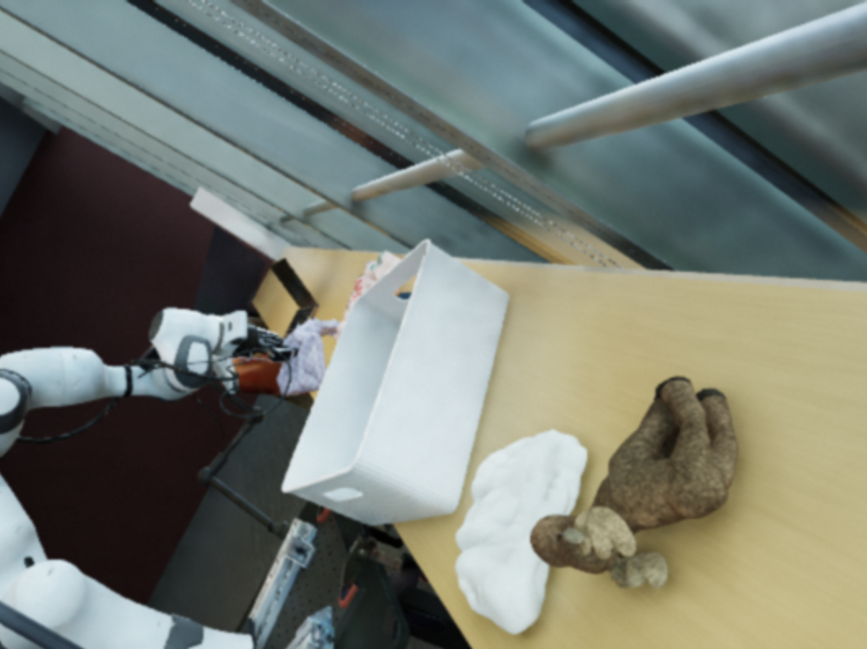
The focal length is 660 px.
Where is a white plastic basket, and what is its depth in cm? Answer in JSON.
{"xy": [418, 383], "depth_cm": 89.6}
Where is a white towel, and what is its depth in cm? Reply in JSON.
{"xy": [509, 506], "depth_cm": 70.5}
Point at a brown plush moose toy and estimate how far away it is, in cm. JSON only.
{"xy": [669, 461], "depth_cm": 51.6}
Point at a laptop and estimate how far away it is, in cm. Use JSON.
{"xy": [288, 280], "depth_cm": 249.8}
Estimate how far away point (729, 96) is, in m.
0.480
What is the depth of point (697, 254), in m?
0.843
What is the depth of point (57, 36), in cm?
155.6
